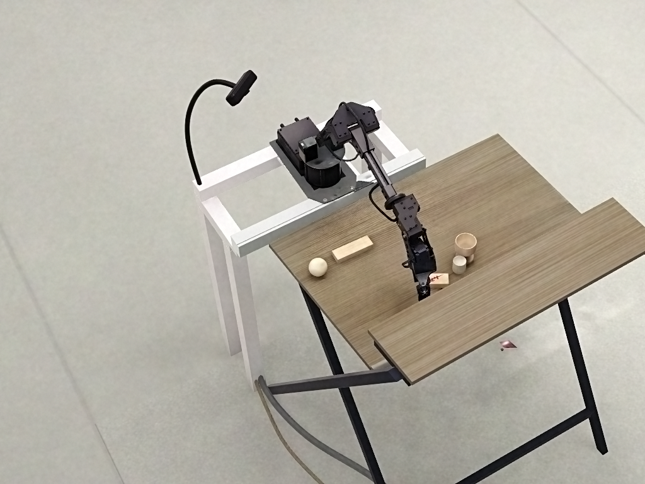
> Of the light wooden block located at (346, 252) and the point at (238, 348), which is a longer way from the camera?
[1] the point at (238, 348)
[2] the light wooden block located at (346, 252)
[1] the point at (238, 348)
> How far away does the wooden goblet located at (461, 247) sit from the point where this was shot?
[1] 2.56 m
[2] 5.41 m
[1] 2.56 m
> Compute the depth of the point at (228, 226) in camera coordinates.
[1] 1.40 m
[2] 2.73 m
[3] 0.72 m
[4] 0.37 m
[2] 2.73 m
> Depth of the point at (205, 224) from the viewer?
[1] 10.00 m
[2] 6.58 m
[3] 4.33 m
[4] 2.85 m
[4] 2.85 m
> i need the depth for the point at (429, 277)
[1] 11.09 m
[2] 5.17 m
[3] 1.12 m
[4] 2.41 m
[4] 2.41 m
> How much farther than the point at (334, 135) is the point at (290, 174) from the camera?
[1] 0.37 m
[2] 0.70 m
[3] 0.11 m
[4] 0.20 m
[1] 0.37 m
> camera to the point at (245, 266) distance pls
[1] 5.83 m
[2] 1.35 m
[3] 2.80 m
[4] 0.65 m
[3] 2.80 m
